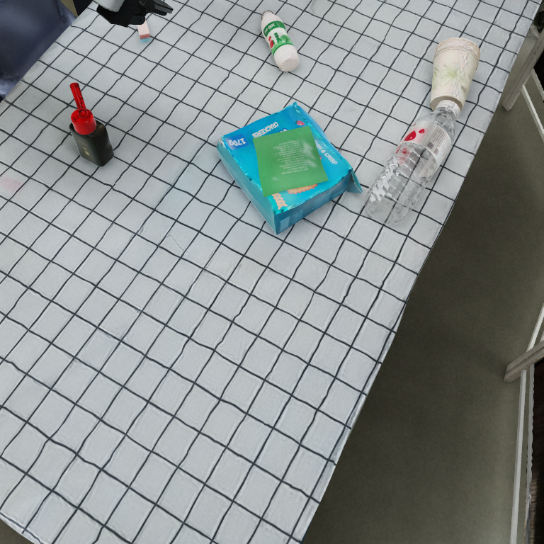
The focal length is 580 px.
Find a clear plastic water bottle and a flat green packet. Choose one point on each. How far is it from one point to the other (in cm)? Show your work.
Clear plastic water bottle: at (416, 163), depth ≈ 81.0 cm
Flat green packet: at (301, 159), depth ≈ 81.6 cm
Difference in the image plane ≈ 16.2 cm
Depth difference = 81.6 - 81.0 = 0.6 cm
Total distance = √(difference in the image plane² + depth difference²) = √(16.2² + 0.6²) = 16.2 cm
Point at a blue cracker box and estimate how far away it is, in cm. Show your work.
Pixel: (335, 164)
Edges: (263, 117), (310, 213)
Span in pixels = √((310 - 263)² + (213 - 117)²) = 107 px
Actual span ≈ 16.1 cm
Depth = focal length · actual span / span in pixels = 580 · 16.1 / 107 = 87.3 cm
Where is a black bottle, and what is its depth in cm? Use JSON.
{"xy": [86, 147], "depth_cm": 83.5}
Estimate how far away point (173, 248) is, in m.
0.816
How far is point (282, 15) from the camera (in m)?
1.015
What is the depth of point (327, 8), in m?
1.028
